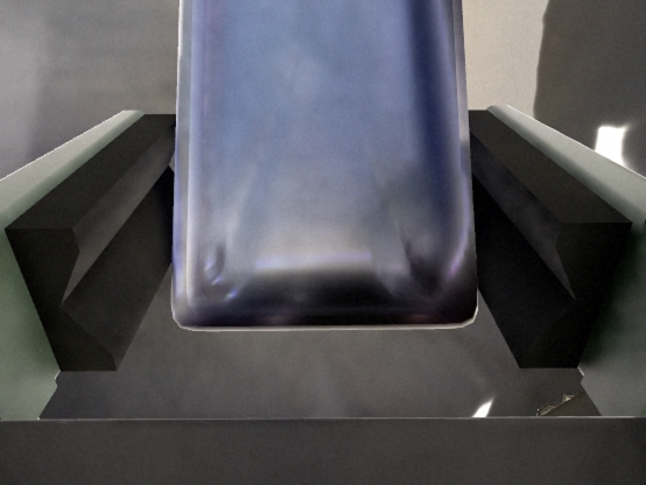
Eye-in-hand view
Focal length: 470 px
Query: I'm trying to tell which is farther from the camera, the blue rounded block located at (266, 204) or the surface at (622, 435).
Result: The blue rounded block located at (266, 204).
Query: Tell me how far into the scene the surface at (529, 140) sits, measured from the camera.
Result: 7.6 centimeters.
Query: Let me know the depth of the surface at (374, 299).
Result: 8.2 centimeters.
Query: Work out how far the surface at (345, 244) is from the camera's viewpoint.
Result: 8.5 centimeters.
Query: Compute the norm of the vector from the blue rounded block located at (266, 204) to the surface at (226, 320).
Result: 2.3 centimeters.
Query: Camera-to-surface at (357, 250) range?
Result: 8.5 centimeters.
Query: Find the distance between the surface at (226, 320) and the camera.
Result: 7.7 centimeters.
